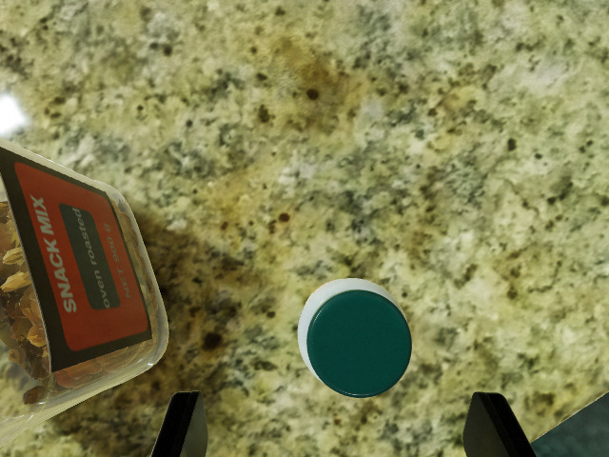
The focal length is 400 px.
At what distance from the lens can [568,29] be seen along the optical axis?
0.915 ft

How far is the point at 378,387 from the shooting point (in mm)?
150

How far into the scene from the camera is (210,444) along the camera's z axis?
0.819ft

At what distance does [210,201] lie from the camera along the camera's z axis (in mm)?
270

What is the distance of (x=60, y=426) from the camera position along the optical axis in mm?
253

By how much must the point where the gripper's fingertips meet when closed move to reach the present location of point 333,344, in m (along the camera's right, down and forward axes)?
(0.002, -0.004, 0.033)

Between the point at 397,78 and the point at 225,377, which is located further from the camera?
the point at 397,78

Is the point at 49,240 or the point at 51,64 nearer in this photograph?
the point at 49,240

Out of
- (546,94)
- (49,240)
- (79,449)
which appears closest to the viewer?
(49,240)

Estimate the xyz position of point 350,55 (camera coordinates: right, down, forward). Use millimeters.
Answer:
(32, -120, 281)

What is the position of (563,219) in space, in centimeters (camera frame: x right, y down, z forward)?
(16.8, -0.6, 26.2)

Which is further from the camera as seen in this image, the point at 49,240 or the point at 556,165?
the point at 556,165

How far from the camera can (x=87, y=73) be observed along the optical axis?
28.5cm

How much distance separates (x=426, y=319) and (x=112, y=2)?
0.311 meters

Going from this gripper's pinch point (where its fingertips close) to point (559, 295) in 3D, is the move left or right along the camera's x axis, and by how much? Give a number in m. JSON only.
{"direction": "right", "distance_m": 0.152}

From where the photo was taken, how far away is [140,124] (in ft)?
0.914

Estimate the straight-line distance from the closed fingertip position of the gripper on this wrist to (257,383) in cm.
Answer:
14.8

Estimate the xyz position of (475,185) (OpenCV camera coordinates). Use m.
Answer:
(0.113, -0.029, 0.266)

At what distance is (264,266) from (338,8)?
0.189m

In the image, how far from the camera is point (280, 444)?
248 millimetres

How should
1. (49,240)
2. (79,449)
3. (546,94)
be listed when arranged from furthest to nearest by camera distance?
1. (546,94)
2. (79,449)
3. (49,240)

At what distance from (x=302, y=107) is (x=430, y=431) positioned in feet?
0.736

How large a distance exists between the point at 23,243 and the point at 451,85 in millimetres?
262

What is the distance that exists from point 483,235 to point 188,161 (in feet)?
0.662

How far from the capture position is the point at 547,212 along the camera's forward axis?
0.263 m

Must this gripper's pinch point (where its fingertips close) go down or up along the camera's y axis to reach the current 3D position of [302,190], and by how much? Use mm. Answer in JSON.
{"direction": "up", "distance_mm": 73}

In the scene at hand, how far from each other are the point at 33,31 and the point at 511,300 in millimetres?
378
